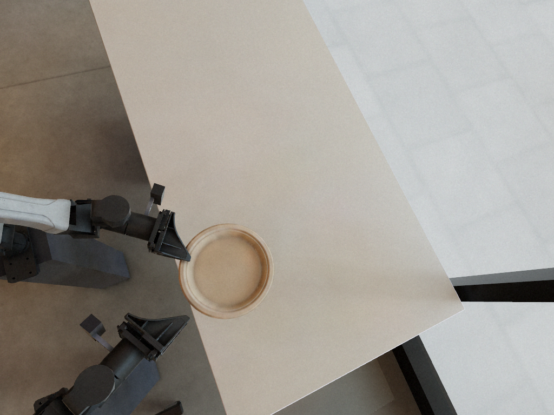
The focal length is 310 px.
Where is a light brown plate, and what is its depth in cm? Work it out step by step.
Pixel: (244, 259)
Edge pixels: (191, 305), (260, 236)
Span in pixels = √((260 − 191)² + (305 − 236)²) = 98 px
True span ≈ 22.7 cm
Distance = focal length × true span / span in pixels = 310 × 22.7 / 98 = 71.8 cm
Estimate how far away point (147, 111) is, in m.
1.022
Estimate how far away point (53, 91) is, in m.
1.777
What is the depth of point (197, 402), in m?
1.449
